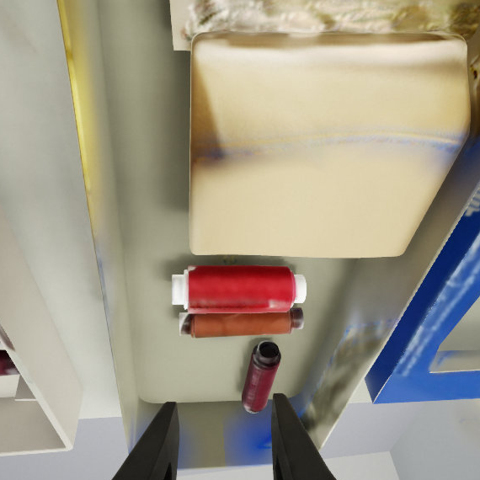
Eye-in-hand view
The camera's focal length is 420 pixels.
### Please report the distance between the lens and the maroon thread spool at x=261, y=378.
It's roughly 234 mm from the lens.

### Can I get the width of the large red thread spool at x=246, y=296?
Looks like 21 mm.

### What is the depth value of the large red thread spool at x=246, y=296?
It's roughly 178 mm from the lens.

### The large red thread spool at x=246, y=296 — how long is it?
It comes to about 59 mm.

